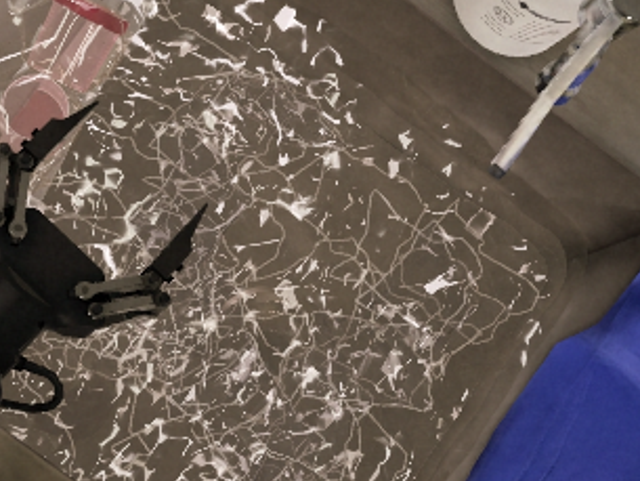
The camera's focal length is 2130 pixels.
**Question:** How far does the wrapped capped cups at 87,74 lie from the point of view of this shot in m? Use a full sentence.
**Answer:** The scene depth at the wrapped capped cups at 87,74 is 1.35 meters.

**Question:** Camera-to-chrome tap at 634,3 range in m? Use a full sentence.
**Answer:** The distance from the camera to the chrome tap at 634,3 is 1.13 meters.

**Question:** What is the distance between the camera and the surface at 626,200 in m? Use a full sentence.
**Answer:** The camera's distance to the surface at 626,200 comes out to 1.51 meters.

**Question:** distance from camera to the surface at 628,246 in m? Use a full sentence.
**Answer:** From the viewpoint of this photo, the surface at 628,246 is 1.55 meters away.

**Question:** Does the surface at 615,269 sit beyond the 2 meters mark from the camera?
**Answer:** No

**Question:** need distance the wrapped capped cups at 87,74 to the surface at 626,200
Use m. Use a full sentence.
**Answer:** Measured point to point, the wrapped capped cups at 87,74 and the surface at 626,200 are 0.40 meters apart.

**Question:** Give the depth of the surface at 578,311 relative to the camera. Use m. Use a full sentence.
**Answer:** In camera coordinates, the surface at 578,311 has a depth of 1.56 meters.

